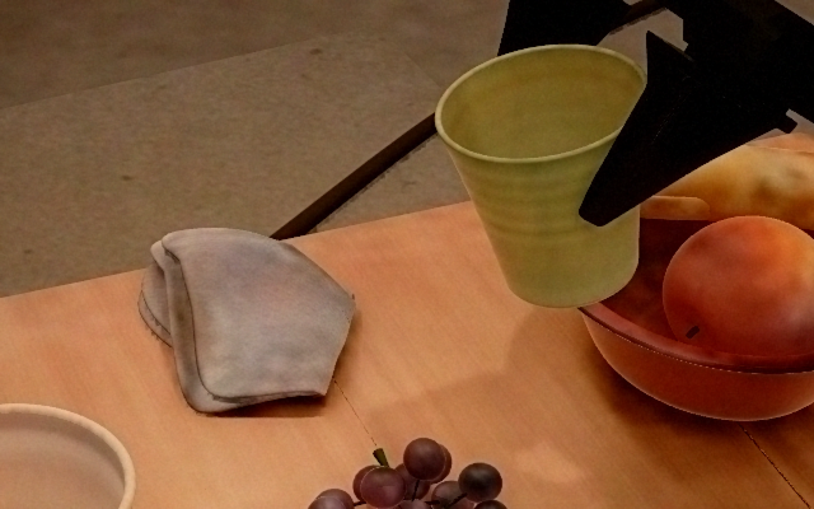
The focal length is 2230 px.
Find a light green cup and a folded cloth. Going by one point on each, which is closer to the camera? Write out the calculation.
Light green cup: pixel (508, 141), depth: about 85.4 cm
Folded cloth: pixel (247, 316), depth: about 95.0 cm
Depths: 85.4 < 95.0
Closer to the camera: light green cup
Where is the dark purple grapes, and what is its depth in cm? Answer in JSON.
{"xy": [375, 485], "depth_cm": 83.9}
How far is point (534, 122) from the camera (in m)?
0.855
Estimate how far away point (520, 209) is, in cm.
80.2
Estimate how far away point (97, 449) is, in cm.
74.9
